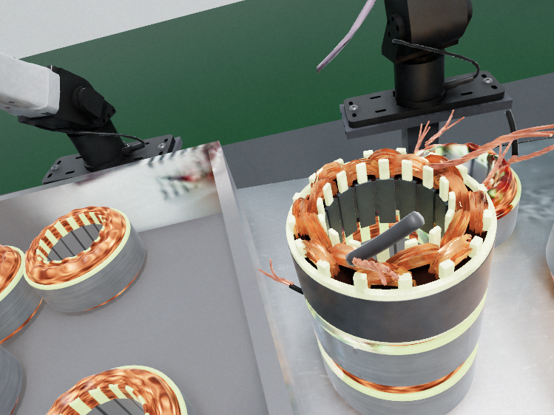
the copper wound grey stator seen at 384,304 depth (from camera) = 19.6 cm
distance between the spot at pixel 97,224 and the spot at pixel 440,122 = 164.6 cm
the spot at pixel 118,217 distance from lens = 43.8 cm
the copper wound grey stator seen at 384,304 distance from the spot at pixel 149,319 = 27.3 cm
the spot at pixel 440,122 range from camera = 178.3 cm
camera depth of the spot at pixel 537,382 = 29.2 cm
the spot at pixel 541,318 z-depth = 32.6 cm
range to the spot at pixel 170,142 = 62.3 cm
